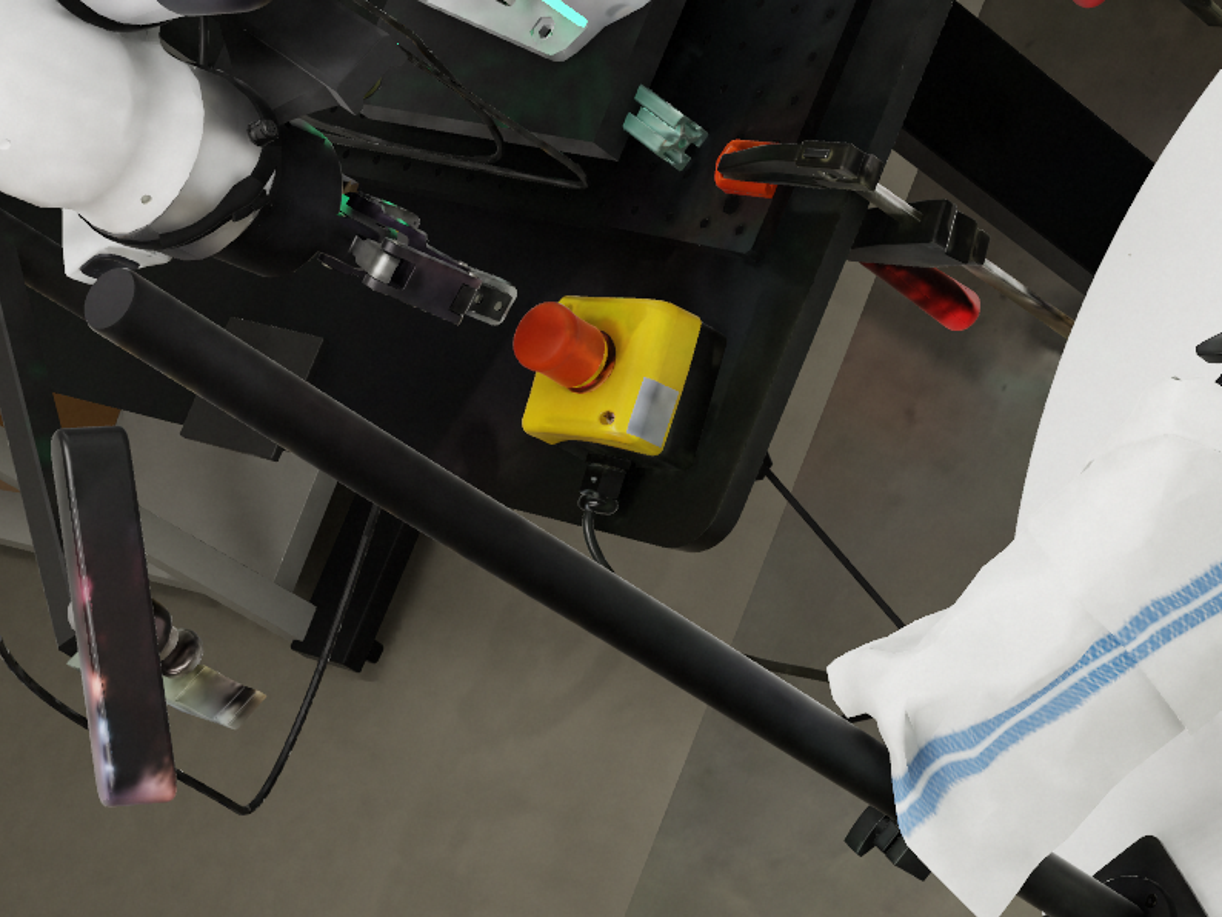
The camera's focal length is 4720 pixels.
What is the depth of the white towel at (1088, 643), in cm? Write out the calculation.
True span ≈ 12.1 cm
Opposite edges: (1005, 549), (1172, 739)
Span in pixels = √((1172 − 1005)² + (739 − 549)²) = 253 px
Depth = focal length × true span / span in pixels = 4720 × 12.1 / 253 = 225.7 cm
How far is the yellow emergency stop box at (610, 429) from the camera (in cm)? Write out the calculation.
True span ≈ 11.5 cm
Opposite edges: (587, 510), (648, 298)
Span in pixels = √((648 − 587)² + (510 − 298)²) = 221 px
Depth = focal length × true span / span in pixels = 4720 × 11.5 / 221 = 245.6 cm
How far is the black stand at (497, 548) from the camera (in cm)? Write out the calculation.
True span ≈ 2.7 cm
Opposite edges: (484, 570), (519, 515)
Span in pixels = √((519 − 484)² + (570 − 515)²) = 65 px
Depth = focal length × true span / span in pixels = 4720 × 2.7 / 65 = 196.1 cm
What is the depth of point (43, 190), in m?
2.155
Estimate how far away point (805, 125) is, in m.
2.473
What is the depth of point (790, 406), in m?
3.571
